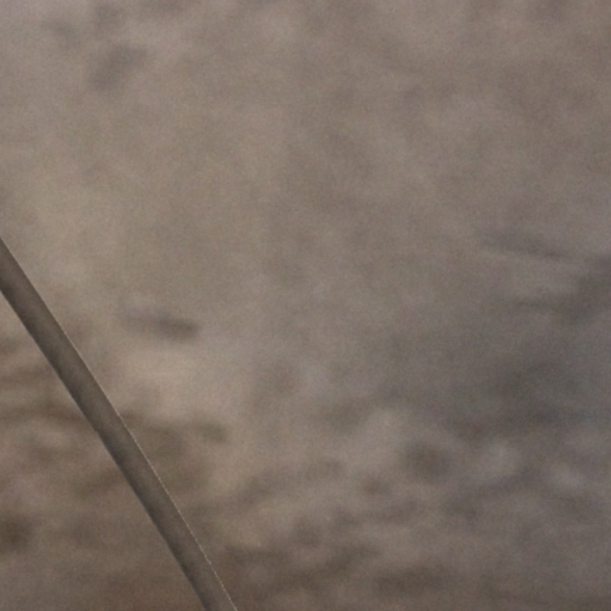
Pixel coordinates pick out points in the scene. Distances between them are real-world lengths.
A straight line from the point at column 254, row 94 to the point at column 38, row 461 would be 1.4 inches long.
The vector from the point at column 583, row 9 to the point at column 25, row 455 has a length of 2.2 inches.
Out of the point at column 583, row 9 and the point at column 254, row 452, the one further from the camera is the point at column 254, row 452.
In this image, the depth of the point at column 25, row 455 is roughly 4.9 inches.
The camera depth at the point at column 38, row 461 is 4.9 inches.
From the lens, the point at column 573, row 356 is about 4.6 inches away.
The camera sees the point at column 129, row 327 at a depth of 4.7 inches.
